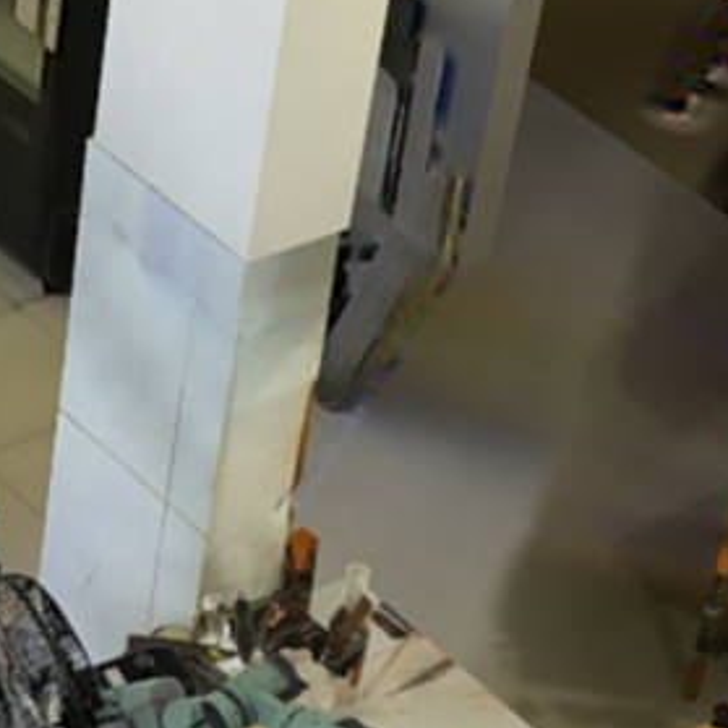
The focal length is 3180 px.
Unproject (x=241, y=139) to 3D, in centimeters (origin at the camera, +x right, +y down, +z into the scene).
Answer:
(-15.5, -28.5, 405.7)

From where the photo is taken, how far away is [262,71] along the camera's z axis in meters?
3.983

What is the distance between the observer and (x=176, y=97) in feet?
13.579

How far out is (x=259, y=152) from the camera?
4.036 metres

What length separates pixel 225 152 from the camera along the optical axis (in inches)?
161.06

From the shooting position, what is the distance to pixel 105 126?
4280mm

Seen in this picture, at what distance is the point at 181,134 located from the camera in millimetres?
4154

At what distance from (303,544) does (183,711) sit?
0.964 m

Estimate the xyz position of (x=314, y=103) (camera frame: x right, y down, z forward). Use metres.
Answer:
(-0.062, -0.330, 4.045)

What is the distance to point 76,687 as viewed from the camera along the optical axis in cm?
386.8

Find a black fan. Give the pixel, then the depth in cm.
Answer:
(129, 671), 406.8 cm

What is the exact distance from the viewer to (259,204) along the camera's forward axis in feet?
13.390
